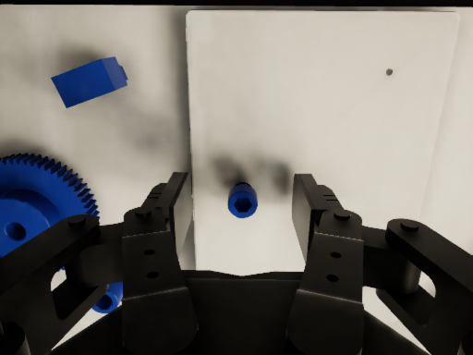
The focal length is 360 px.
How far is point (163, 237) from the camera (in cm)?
9.0
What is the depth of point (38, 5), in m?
0.150
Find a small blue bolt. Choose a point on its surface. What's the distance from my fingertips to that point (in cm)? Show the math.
Where the fingertips would meet: pixel (242, 198), depth ≈ 15.3 cm
Small blue bolt: pixel (242, 207), depth ≈ 15.6 cm
Ahead = object depth − fingertip depth = 15.6 − 15.3 = 0.3 cm
Right of the fingertips ≈ 0.0 cm
Down from the fingertips ≈ 0.4 cm
Total distance = √(ahead² + right² + down²) = √(0.3² + 0.0² + 0.4²) = 0.5 cm
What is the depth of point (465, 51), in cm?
15.5
